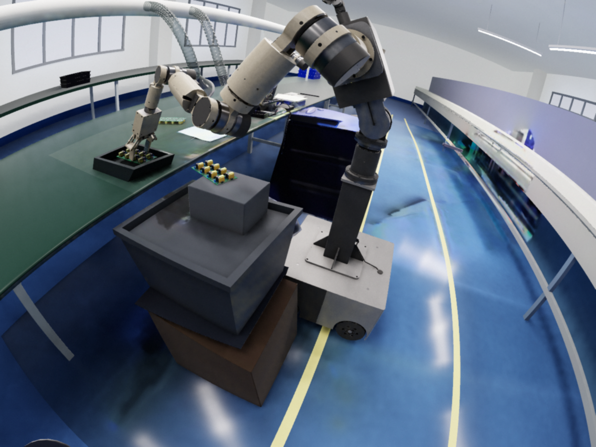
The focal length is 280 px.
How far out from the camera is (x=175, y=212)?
0.837 meters

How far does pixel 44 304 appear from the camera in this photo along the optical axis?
1.007 metres

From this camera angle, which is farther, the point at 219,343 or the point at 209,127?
the point at 219,343

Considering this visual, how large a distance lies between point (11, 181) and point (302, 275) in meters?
1.304

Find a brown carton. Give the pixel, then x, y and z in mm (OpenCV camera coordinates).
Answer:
(238, 365), at (-180, 430, 756)

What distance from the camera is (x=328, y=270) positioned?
1.207 metres

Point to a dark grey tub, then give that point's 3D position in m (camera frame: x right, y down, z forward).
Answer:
(247, 236), at (-0.144, 0.037, 0.784)

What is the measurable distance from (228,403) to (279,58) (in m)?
1.147

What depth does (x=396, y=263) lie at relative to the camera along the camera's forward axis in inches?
69.54

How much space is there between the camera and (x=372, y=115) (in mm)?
867

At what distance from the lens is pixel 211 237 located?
0.757m

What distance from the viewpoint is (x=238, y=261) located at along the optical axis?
27.22 inches

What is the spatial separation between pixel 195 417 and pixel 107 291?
814mm

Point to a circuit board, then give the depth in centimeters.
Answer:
[213, 171], 81.7 centimeters

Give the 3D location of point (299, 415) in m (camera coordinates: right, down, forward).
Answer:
(0.005, 0.753, 0.913)

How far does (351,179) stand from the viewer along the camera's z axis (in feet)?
3.381

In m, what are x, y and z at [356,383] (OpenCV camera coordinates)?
(0.255, 0.698, 1.057)

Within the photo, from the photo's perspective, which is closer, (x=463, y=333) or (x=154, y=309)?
(x=154, y=309)

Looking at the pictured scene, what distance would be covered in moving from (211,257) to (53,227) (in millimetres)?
461

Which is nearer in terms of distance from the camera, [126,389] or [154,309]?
[154,309]
